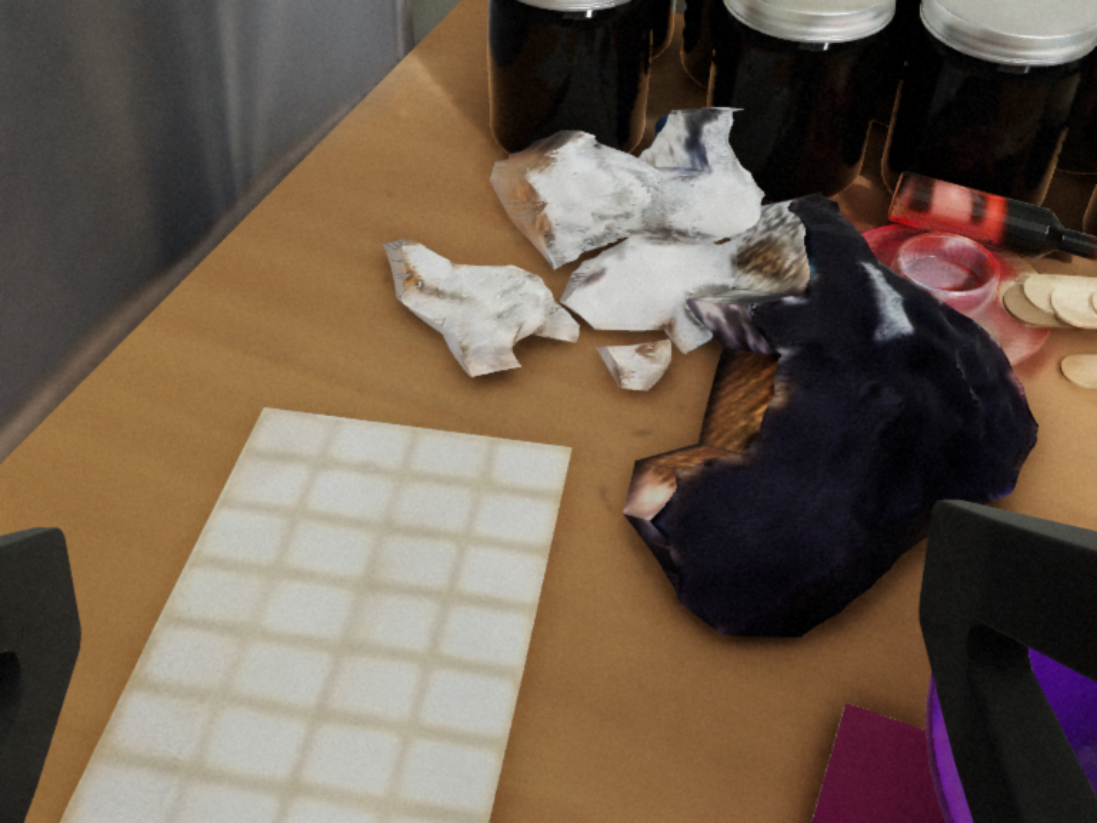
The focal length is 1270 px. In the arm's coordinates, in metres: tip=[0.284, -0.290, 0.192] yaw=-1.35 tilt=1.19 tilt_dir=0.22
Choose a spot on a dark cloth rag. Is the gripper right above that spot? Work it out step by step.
Dark cloth rag: at (890, 395)
Where the gripper would land: below the image
Error right in the image ≈ 0.124 m
Error up in the image ≈ 0.227 m
Image right, in the arm's axes = (cos(yaw), sin(yaw)) = (cos(-1.35), sin(-1.35)) = (0.219, -0.976)
Image up, in the arm's axes = (-sin(yaw), cos(yaw)) = (0.976, 0.219)
Move = error right × image right + error up × image up = 0.124 × (0.219, -0.976) + 0.227 × (0.976, 0.219) = (0.249, -0.071) m
New position = tip + move = (0.284, -0.290) + (0.249, -0.071) = (0.533, -0.361) m
Length of the move = √(0.249² + (-0.071)²) = 0.259 m
Lined up (within 0.02 m)? 0.259 ≥ 0.02, so no
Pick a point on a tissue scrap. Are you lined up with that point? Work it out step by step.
Tissue scrap: at (513, 310)
Where the gripper would land: below the image
Error right in the image ≈ -0.006 m
Error up in the image ≈ 0.302 m
Image right, in the arm's axes = (cos(yaw), sin(yaw)) = (cos(-1.35), sin(-1.35)) = (0.219, -0.976)
Image up, in the arm's axes = (-sin(yaw), cos(yaw)) = (0.976, 0.219)
Move = error right × image right + error up × image up = -0.006 × (0.219, -0.976) + 0.302 × (0.976, 0.219) = (0.293, 0.072) m
New position = tip + move = (0.284, -0.290) + (0.293, 0.072) = (0.577, -0.218) m
Length of the move = √(0.293² + 0.072²) = 0.302 m
Lined up (within 0.02 m)? 0.302 ≥ 0.02, so no
